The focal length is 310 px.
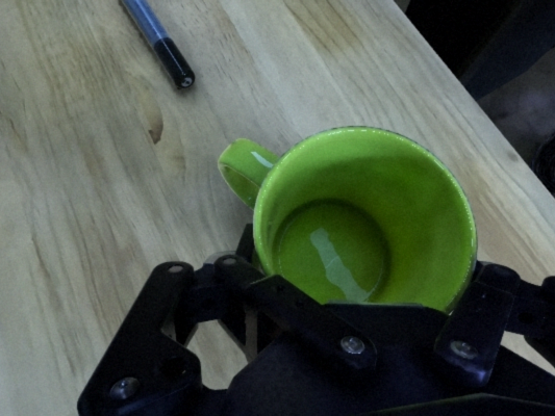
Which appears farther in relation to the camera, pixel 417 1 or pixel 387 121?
pixel 417 1

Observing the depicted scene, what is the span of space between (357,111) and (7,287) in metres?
0.277

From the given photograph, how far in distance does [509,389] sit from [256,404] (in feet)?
0.184

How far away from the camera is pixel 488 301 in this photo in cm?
8.8

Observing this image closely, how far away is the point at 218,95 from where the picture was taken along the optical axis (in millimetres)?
249

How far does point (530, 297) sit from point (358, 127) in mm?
88

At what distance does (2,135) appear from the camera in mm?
241

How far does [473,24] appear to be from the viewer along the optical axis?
0.401 m

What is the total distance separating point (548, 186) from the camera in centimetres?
90.5

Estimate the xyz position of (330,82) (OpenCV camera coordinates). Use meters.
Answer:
(0.043, -0.102, 0.251)

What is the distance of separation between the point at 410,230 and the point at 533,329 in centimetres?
7.0

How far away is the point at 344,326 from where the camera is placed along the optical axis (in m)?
0.078

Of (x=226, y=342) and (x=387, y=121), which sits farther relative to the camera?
(x=387, y=121)

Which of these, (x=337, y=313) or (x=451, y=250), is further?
(x=451, y=250)

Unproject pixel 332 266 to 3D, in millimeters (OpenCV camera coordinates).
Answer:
(36, 38, 200)

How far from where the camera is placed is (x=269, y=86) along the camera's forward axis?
25.1 centimetres

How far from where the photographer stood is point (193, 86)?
25.2cm
